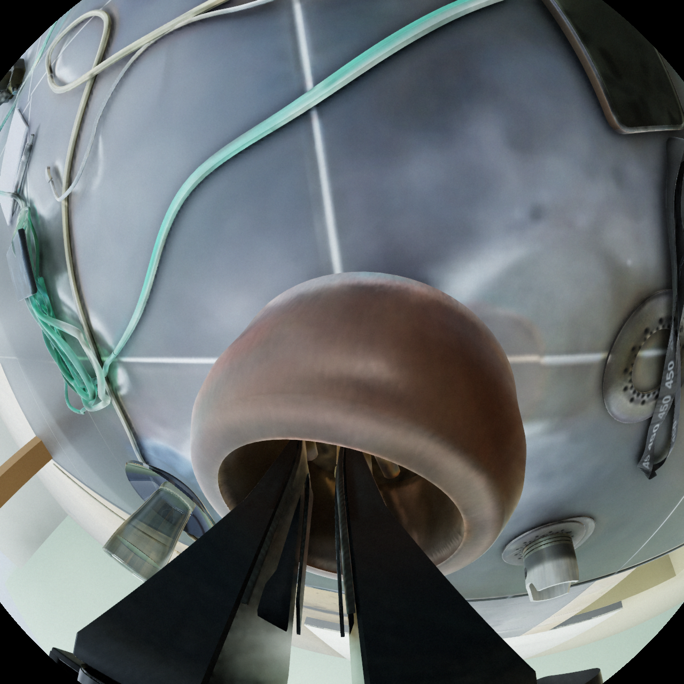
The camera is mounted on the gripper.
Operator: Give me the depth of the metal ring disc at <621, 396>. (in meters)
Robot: 0.134 metres
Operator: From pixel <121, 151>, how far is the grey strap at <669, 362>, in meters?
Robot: 0.425 metres
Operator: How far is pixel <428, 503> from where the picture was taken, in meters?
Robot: 0.095 metres
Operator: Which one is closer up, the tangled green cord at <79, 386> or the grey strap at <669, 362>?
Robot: The grey strap
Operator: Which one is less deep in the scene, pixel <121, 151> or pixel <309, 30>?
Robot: Pixel <309, 30>
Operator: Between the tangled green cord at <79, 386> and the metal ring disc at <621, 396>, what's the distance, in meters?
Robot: 0.518 metres
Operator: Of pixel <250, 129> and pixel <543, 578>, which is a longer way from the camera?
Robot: Pixel <543, 578>
